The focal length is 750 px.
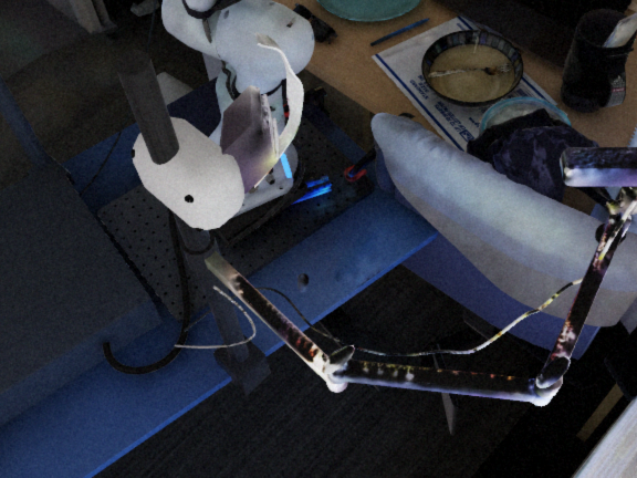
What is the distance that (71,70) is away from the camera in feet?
8.871

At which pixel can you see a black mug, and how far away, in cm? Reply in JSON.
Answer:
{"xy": [604, 86], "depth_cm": 140.3}

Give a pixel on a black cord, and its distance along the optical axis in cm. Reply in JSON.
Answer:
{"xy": [185, 325], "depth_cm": 127.9}

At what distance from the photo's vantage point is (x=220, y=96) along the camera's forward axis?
1228mm

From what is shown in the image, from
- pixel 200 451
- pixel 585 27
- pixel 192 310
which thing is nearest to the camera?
pixel 192 310

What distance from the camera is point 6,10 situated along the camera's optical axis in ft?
9.507

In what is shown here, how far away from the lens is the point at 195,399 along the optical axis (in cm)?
123.8

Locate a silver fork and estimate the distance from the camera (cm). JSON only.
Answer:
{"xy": [489, 72], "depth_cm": 149.6}

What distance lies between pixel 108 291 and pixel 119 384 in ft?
0.522

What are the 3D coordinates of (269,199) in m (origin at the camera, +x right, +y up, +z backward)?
(-0.091, 0.072, -1.372)

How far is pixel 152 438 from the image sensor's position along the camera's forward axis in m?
1.955

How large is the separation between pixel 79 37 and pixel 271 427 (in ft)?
5.571

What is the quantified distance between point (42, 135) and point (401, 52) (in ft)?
4.836

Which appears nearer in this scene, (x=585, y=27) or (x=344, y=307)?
(x=585, y=27)

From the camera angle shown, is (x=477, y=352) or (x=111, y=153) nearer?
(x=111, y=153)

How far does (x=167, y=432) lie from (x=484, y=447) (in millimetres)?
824

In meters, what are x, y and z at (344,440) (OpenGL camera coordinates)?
(0.067, -0.521, -1.924)

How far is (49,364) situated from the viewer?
1191mm

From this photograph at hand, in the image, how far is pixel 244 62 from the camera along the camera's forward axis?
1109 mm

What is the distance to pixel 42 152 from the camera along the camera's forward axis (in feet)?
4.608
